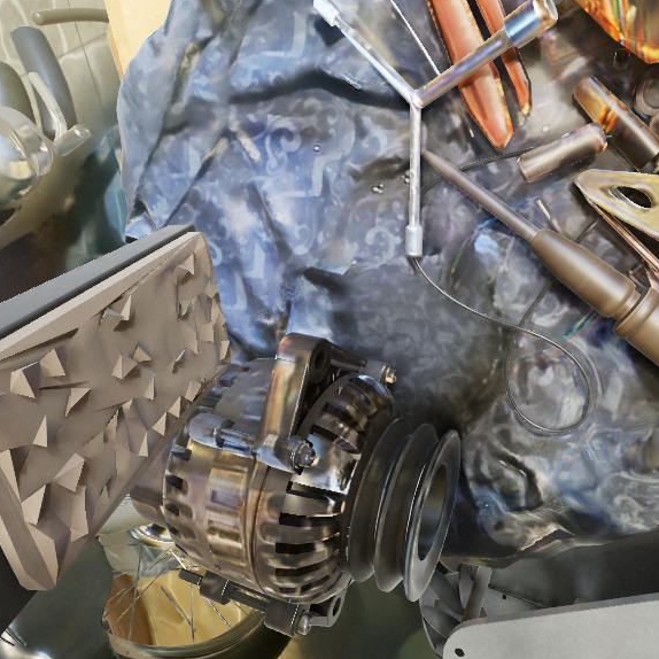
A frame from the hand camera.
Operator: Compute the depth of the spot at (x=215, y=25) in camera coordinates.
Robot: 32.3 cm
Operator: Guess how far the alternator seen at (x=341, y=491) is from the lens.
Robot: 26.1 cm
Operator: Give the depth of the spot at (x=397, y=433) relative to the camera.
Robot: 28.6 cm
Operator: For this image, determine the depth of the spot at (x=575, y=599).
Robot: 65.6 cm
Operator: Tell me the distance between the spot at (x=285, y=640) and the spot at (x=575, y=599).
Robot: 49.4 cm
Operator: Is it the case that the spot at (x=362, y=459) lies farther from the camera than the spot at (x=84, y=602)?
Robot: nope
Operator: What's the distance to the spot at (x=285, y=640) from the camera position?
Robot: 90.2 cm
